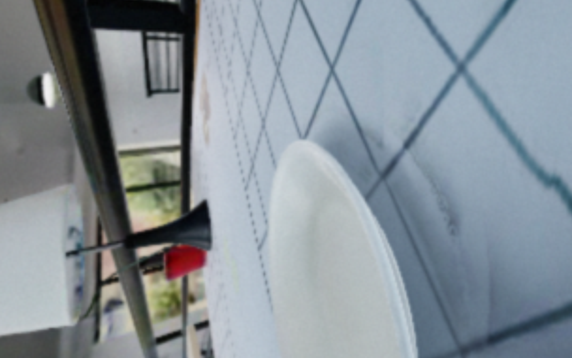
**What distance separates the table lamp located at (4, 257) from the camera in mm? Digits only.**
659

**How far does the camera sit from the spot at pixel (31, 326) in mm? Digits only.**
706

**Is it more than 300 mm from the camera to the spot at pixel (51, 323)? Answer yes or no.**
Yes

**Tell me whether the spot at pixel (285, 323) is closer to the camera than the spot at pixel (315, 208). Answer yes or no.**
No

